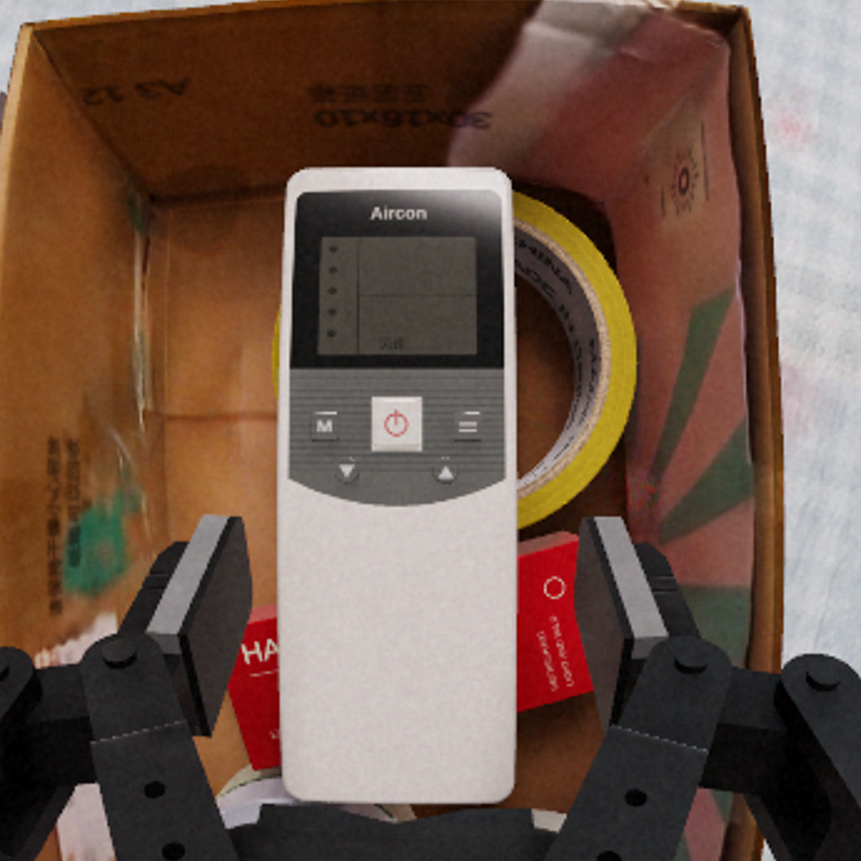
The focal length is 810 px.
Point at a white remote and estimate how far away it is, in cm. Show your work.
Location: (403, 390)
Edge pixels: (277, 485), (515, 485)
Apparent size = 515 - 277 = 238 px
Real size ≈ 5.4 cm
Distance from the camera = focal length × real size / apparent size = 810 × 5.4 / 238 = 18.4 cm
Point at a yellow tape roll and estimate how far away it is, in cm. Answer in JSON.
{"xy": [610, 358], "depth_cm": 20.1}
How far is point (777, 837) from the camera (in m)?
0.093
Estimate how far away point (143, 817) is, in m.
0.071
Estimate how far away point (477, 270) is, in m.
0.185
